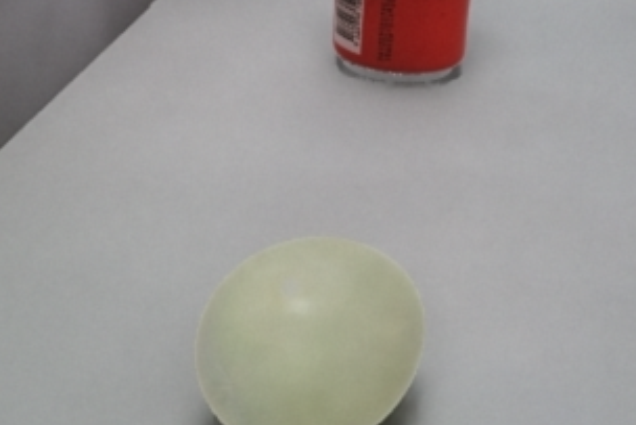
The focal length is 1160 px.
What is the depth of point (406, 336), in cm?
25.9
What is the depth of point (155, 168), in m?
0.39
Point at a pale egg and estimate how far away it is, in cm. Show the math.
Position in the image: (314, 359)
Edges: (195, 345), (424, 345)
Size in pixels = 424 - 195 = 229 px
Physical size: about 5.1 cm
Distance from the camera = focal length * physical size / size in pixels = 1160 * 5.1 / 229 = 25.8 cm
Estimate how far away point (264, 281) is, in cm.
24.9
